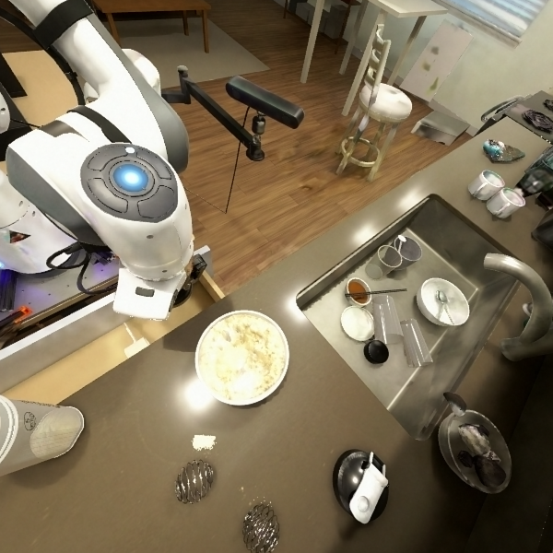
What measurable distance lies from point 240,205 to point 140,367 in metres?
1.627

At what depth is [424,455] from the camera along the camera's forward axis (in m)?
0.468

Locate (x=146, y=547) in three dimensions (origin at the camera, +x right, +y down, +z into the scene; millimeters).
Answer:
(-187, 389, 359)

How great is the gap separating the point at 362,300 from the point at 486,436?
441 mm

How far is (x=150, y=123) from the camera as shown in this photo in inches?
10.46

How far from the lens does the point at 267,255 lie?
5.727ft

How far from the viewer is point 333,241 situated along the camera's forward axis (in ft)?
2.249

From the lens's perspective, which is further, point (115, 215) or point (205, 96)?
point (205, 96)

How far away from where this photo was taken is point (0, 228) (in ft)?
1.604

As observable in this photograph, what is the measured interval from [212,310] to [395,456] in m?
0.462

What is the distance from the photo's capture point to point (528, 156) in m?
1.142

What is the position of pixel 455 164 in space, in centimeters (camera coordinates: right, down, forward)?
(74.6, -46.5, 99.3)

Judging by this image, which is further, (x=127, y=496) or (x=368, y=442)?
(x=368, y=442)

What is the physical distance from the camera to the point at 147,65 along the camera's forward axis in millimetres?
634

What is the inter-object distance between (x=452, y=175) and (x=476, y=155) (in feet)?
0.837

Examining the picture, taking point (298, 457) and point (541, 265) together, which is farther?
point (541, 265)

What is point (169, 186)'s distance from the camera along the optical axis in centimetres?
21.4
